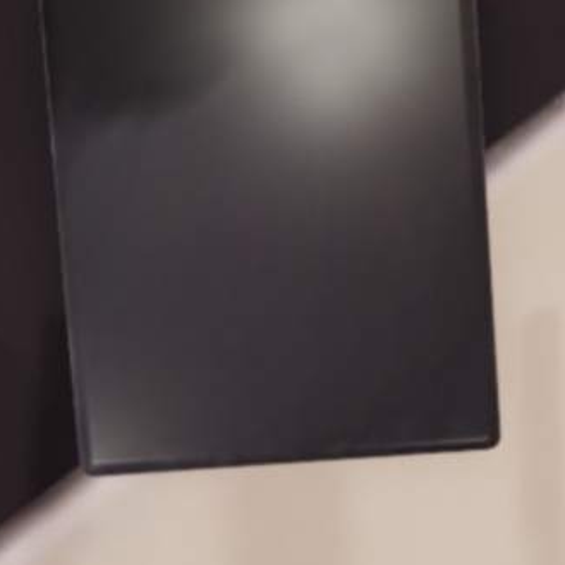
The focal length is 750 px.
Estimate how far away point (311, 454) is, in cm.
15.3
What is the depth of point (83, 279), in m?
0.151
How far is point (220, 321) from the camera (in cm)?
15.1
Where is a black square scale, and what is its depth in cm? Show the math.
Location: (201, 143)
Opposite edges: (59, 226), (485, 196)
Apparent span = √((485 - 59)² + (226 - 196)²) = 427 px
Real span ≈ 8.5 cm
Distance from the camera = focal length · real span / apparent span = 750 · 8.5 / 427 = 14.9 cm
